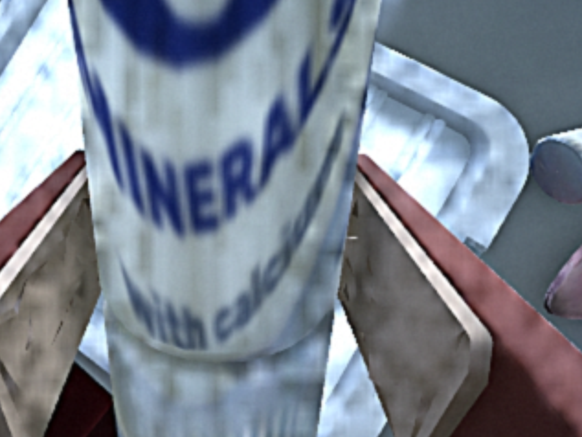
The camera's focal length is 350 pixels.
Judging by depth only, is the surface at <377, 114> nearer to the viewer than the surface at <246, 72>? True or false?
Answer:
False
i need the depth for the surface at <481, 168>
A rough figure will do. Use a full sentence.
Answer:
From where the picture was taken, the surface at <481, 168> is about 19 centimeters away.
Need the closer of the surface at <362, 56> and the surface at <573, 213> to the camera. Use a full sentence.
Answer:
Of the surface at <573, 213> and the surface at <362, 56>, the one nearer the lens is the surface at <362, 56>.
